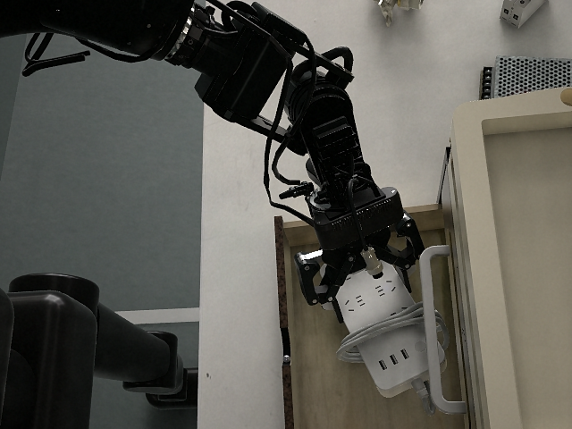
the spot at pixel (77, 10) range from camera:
0.51 meters.
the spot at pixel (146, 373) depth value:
1.13 meters.
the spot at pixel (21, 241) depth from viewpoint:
1.82 meters.
